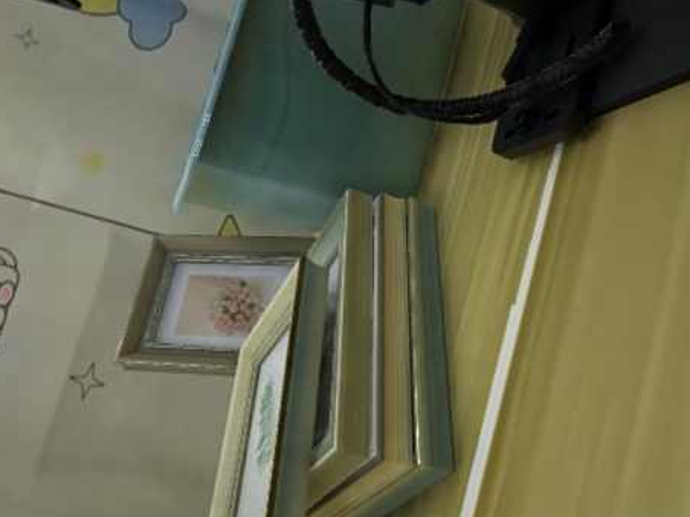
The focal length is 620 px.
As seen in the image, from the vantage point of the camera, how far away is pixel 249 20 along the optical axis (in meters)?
0.434

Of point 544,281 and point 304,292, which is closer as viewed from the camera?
point 544,281

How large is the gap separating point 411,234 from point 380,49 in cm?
15.3

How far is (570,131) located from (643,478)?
15.9 centimetres

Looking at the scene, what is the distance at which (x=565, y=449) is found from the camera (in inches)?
10.03

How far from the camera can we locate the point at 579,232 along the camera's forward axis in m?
0.289

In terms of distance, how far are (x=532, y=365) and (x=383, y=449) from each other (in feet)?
0.279

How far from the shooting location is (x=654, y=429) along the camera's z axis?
219mm

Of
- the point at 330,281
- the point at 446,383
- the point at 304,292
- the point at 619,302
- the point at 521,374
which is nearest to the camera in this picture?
the point at 619,302

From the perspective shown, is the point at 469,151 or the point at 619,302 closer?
the point at 619,302

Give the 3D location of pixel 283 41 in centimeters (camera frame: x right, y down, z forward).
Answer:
(-4.4, -15.4, 44.2)

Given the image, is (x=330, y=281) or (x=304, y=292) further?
(x=330, y=281)

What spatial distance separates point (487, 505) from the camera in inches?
11.40

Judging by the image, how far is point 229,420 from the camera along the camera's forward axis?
0.476m

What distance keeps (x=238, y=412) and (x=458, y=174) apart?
24.1 centimetres

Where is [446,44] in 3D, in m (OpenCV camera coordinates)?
(0.079, -0.167, 0.495)

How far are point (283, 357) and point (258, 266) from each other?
7.69 inches

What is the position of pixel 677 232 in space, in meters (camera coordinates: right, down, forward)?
(0.121, -0.009, 0.236)

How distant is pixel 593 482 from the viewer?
0.776ft

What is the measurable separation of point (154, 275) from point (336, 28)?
298 mm

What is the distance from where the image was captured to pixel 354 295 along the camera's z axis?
1.247 feet

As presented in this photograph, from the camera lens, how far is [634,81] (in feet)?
0.901

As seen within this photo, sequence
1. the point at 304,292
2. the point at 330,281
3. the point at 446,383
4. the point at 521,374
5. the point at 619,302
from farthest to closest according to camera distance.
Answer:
the point at 330,281 > the point at 304,292 > the point at 446,383 > the point at 521,374 > the point at 619,302
